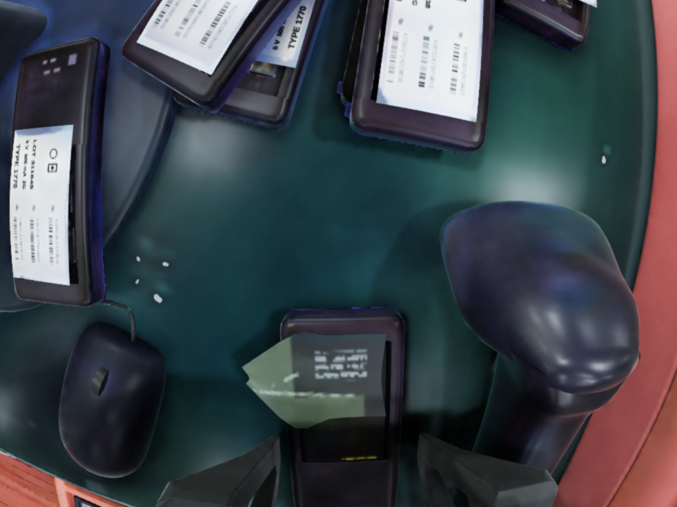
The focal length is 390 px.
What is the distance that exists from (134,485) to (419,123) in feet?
0.731

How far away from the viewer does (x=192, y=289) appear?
0.155 m

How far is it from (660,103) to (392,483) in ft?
0.738

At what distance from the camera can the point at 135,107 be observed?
0.137m

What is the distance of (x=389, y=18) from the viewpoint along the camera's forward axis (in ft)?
0.378

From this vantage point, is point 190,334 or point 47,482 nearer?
point 190,334

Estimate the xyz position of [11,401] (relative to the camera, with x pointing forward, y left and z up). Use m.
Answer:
(0.162, 0.189, -0.090)

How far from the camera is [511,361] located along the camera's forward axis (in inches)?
4.05

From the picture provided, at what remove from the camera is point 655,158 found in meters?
0.148

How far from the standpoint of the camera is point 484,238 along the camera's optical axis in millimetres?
120

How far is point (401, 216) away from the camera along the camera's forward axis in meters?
0.152

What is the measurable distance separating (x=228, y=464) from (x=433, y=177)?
0.128m

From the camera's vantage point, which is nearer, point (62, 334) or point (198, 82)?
point (198, 82)

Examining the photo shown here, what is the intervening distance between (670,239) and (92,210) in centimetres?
24.9

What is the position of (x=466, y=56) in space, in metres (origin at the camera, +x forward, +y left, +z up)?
(0.118, -0.044, 0.067)

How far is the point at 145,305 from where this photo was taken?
0.155m
